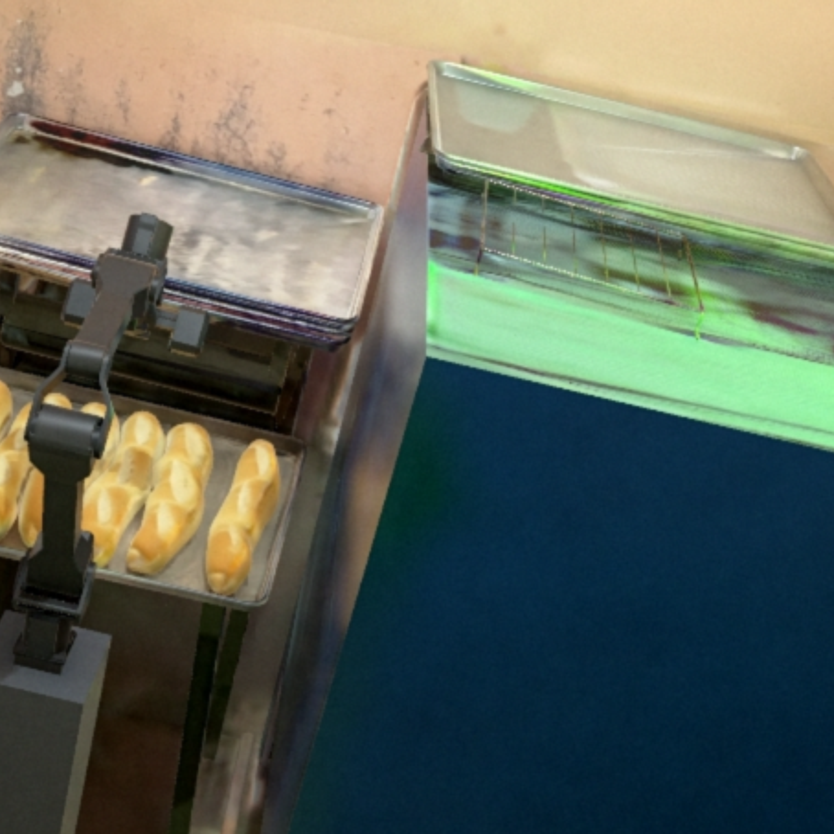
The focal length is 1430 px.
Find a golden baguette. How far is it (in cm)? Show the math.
Location: (182, 450)
Endpoints: (150, 493), (203, 509)
Size in the image = √((203 − 150)² + (509 − 493)²) = 55 px
Actual size ≈ 7.9 cm
Depth = focal length × actual size / size in the image = 1430 × 7.9 / 55 = 205.4 cm
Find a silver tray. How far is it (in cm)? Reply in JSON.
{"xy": [783, 206], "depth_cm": 215.5}
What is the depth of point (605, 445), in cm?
156.9
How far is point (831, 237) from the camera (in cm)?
208.8
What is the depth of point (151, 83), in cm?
240.7
